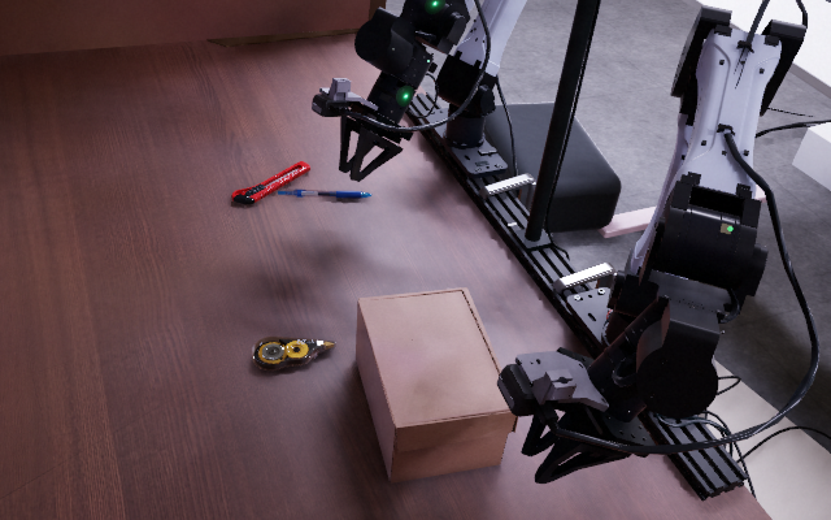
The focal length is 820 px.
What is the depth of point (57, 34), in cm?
154.8
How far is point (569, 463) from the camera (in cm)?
72.6
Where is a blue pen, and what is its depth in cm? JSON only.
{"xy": [349, 195], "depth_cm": 128.4}
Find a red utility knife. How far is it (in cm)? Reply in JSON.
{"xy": [266, 190], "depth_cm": 127.1}
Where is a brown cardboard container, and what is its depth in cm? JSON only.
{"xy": [433, 410], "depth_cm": 85.5}
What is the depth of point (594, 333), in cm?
104.6
